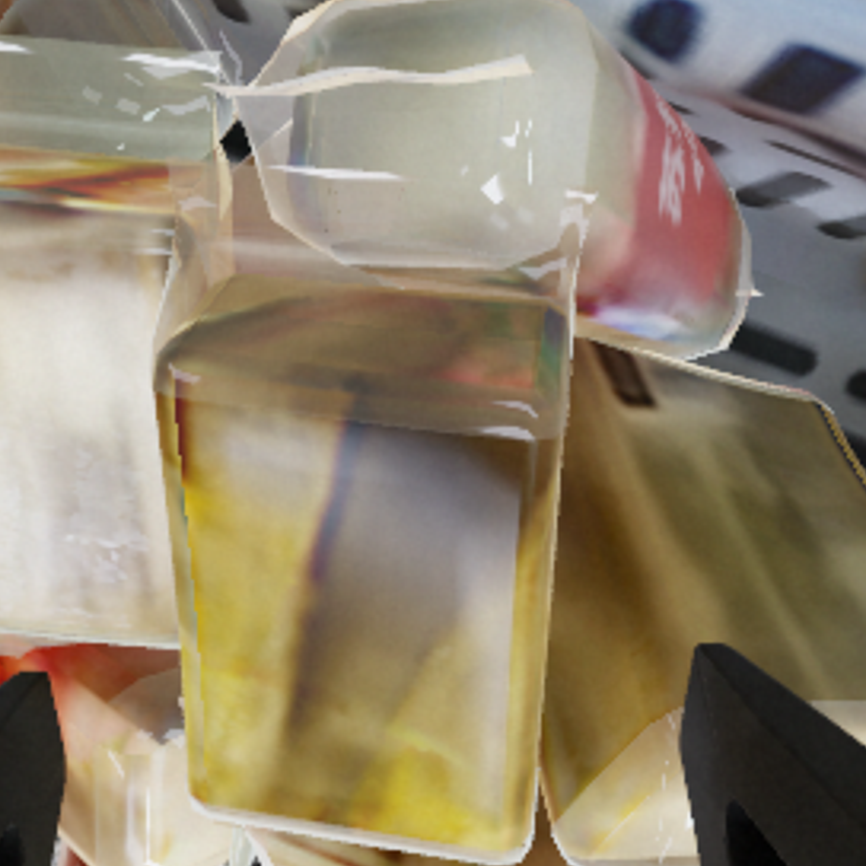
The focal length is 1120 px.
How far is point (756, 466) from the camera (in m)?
0.159
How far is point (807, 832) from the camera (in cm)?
8.2
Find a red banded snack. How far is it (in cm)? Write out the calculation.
Pixel: (526, 109)
Edges: (454, 254), (563, 0)
Apparent span = √((563 - 454)² + (254 - 0)²) = 276 px
True span ≈ 2.7 cm
Distance from the camera = focal length · true span / apparent span = 1120 · 2.7 / 276 = 11.0 cm
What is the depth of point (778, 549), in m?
0.147
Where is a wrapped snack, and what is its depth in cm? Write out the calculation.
Pixel: (339, 517)
Edges: (165, 492), (556, 526)
Apparent span = √((556 - 165)² + (526 - 492)²) = 392 px
True span ≈ 4.2 cm
Distance from the camera = focal length · true span / apparent span = 1120 · 4.2 / 392 = 12.0 cm
